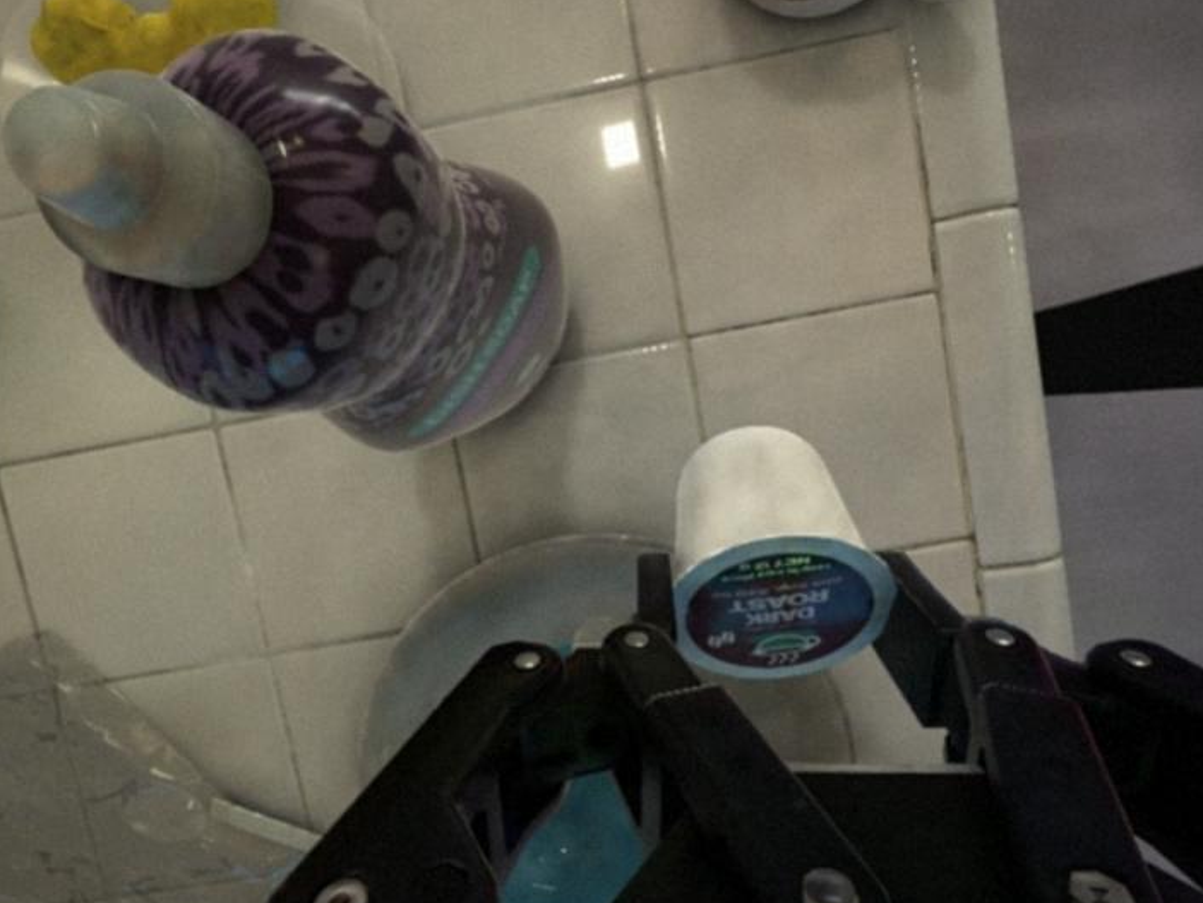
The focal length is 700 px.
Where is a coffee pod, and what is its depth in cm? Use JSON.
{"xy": [749, 588], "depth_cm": 14.3}
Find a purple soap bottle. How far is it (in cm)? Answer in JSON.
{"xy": [364, 252], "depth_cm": 11.5}
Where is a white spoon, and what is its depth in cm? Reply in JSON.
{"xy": [302, 843], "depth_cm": 33.3}
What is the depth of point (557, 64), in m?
0.31
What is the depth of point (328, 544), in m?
0.33
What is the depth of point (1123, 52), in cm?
113.2
